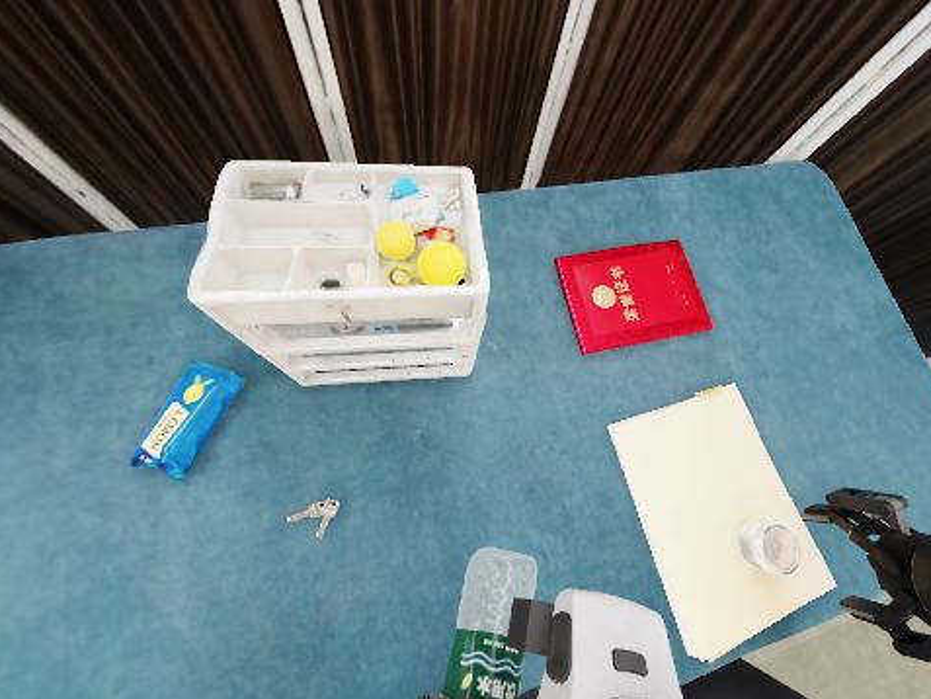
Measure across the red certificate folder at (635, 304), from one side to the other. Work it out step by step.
Real size ≈ 15.9 cm
Opposite edges: (624, 246), (643, 343)
Size in pixels = √((643 − 624)² + (343 − 246)²) = 99 px
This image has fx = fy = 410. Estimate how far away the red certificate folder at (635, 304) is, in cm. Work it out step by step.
Depth = focal length × real size ÷ size in pixels = 410 × 15.9 ÷ 99 = 65.8 cm
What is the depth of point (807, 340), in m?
0.655
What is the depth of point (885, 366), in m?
0.666
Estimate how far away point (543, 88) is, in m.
0.919
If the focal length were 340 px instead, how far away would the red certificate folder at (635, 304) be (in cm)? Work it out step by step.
Depth = focal length × real size ÷ size in pixels = 340 × 15.9 ÷ 99 = 54.6 cm
